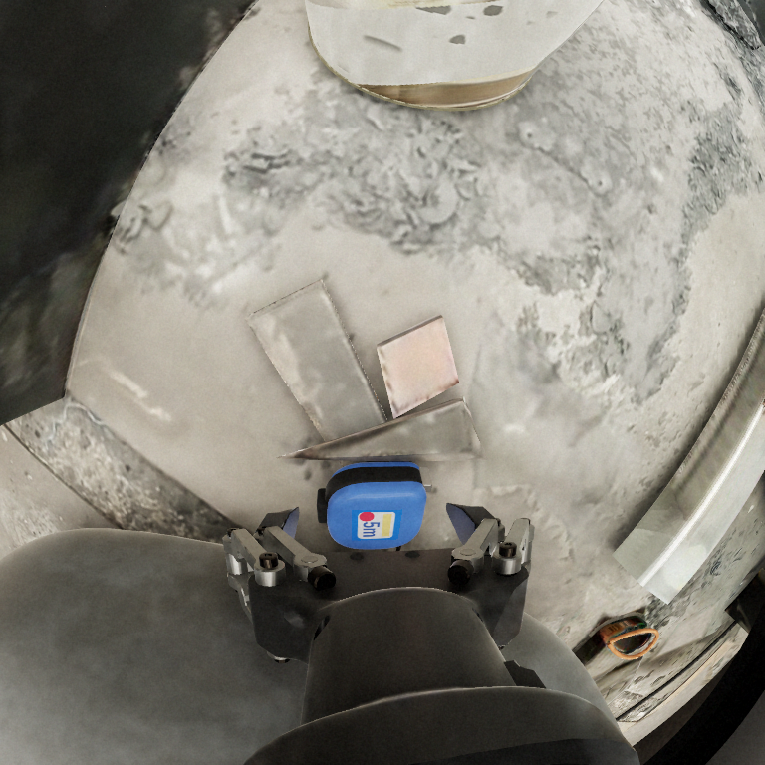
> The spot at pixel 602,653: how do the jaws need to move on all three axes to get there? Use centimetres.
Right by 24.4 centimeters, then down by 21.3 centimeters, then forward by 5.4 centimeters
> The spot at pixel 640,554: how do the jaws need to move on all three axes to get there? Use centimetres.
Right by 21.9 centimeters, then down by 6.5 centimeters, then forward by 0.6 centimeters
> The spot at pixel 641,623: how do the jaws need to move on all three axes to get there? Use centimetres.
Right by 29.4 centimeters, then down by 18.7 centimeters, then forward by 5.5 centimeters
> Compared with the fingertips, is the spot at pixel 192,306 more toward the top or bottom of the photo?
Top
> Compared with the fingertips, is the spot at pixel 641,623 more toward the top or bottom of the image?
Bottom
